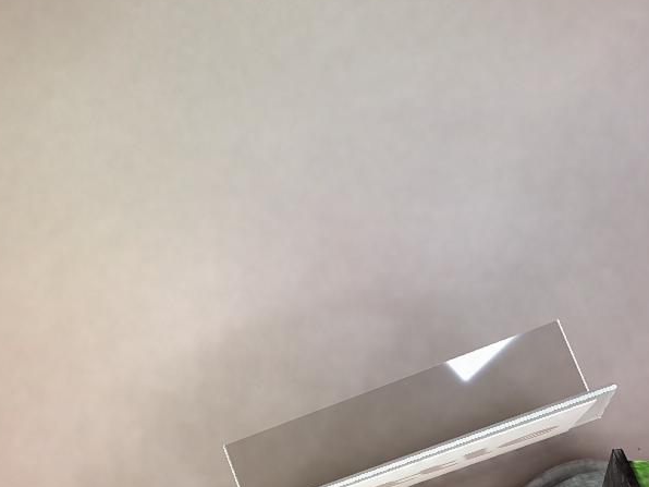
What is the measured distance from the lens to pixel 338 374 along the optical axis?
9.81 inches

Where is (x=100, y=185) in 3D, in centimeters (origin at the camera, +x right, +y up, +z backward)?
(-8.3, 2.1, -27.1)

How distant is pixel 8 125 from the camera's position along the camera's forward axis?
28.0cm

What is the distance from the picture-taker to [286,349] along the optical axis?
253mm

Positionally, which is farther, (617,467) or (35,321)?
(35,321)

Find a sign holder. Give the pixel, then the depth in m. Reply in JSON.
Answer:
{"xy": [304, 451], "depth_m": 0.249}

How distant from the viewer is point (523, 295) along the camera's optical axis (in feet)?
0.780

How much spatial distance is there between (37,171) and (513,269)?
17.8cm

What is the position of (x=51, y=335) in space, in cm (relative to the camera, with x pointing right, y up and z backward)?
(-10.1, -3.4, -27.2)

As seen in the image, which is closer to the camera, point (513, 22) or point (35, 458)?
point (513, 22)

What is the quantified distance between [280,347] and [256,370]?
1.2cm

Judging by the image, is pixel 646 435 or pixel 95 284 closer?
pixel 646 435

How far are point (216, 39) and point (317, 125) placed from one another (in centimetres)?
5.0

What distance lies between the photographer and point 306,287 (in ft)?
0.830

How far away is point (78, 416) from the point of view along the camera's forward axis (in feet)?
0.879

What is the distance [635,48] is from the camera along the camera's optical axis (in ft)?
0.769

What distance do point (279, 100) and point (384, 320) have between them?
0.280 feet

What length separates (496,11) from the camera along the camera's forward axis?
0.244 meters
